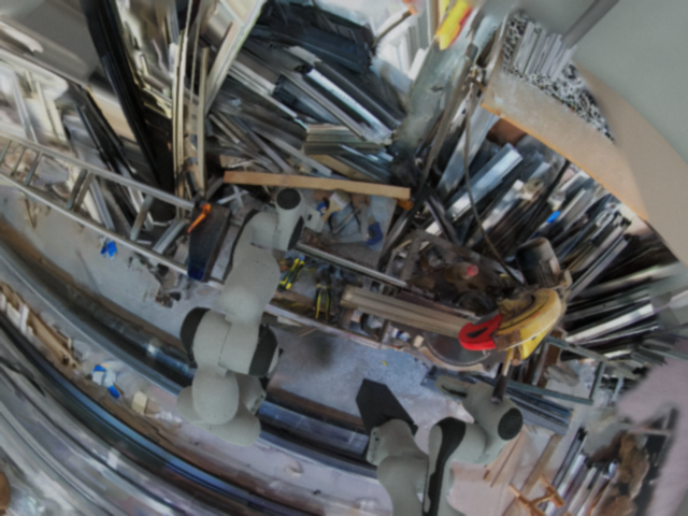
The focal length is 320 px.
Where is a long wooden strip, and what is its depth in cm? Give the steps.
Position in the image: (376, 187)
Endpoints: (224, 176), (409, 192)
Apparent size = √((409 - 224)² + (192 - 176)²) = 186 px
Real size ≈ 74.0 cm
Depth = focal length · real size / apparent size = 320 · 74.0 / 186 = 127.3 cm
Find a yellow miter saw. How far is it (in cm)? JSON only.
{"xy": [539, 309], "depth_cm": 72.3}
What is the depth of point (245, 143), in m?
1.21
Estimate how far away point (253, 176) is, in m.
1.19
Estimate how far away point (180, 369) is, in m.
1.55
